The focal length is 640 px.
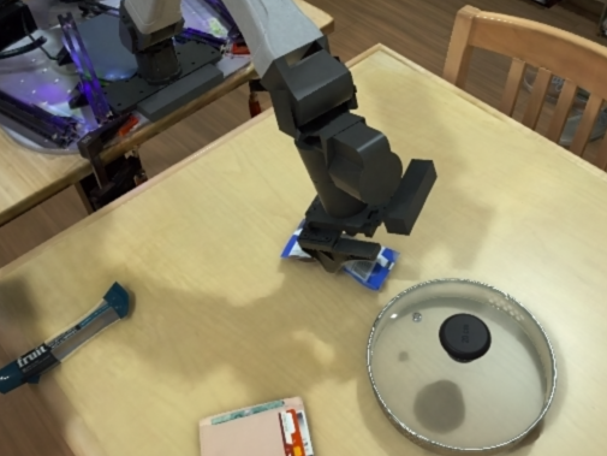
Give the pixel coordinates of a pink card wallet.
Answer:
(257, 433)

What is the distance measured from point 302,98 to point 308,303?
0.942 feet

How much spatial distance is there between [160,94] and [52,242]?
0.911 ft

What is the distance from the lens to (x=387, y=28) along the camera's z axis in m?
2.488

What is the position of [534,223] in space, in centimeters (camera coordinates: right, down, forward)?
(31.3, -0.6, 85.3)

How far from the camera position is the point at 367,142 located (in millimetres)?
607

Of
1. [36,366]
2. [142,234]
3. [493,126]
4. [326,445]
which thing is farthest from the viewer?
[493,126]

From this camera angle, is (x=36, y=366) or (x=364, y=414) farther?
(x=36, y=366)

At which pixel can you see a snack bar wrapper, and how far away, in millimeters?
(11, 379), 752 millimeters

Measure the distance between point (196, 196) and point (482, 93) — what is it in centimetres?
155.6

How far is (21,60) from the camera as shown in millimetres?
1122

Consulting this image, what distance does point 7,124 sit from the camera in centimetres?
101.6

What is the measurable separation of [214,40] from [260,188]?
12.48 inches

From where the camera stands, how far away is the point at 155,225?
89.9 centimetres

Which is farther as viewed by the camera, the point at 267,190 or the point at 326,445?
the point at 267,190

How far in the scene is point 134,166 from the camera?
3.399ft

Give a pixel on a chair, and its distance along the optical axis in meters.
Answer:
(528, 36), 0.978 meters

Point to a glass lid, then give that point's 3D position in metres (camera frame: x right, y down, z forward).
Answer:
[459,343], at (0.161, 0.118, 0.658)

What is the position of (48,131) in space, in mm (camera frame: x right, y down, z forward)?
(-370, -141, 961)

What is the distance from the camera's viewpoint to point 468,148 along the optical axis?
0.952m

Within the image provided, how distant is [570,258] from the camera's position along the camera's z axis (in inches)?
32.02
